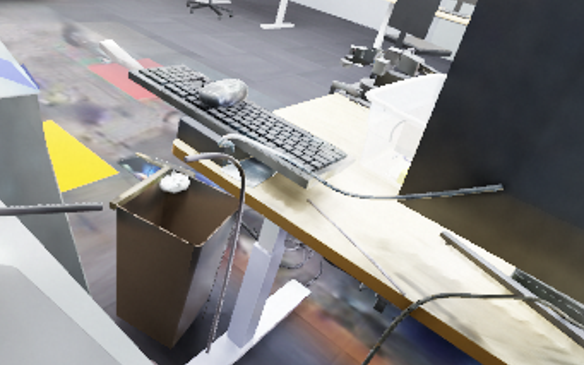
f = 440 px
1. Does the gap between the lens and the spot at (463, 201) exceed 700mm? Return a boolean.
false
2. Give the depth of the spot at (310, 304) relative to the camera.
about 1641mm
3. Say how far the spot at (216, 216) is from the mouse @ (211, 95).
about 658mm
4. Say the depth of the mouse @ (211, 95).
about 732mm
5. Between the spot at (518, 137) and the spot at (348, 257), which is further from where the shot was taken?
the spot at (348, 257)
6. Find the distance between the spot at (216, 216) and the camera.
about 1330mm
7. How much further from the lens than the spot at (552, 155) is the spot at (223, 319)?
about 999mm
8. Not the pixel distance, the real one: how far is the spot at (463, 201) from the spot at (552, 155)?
about 116mm
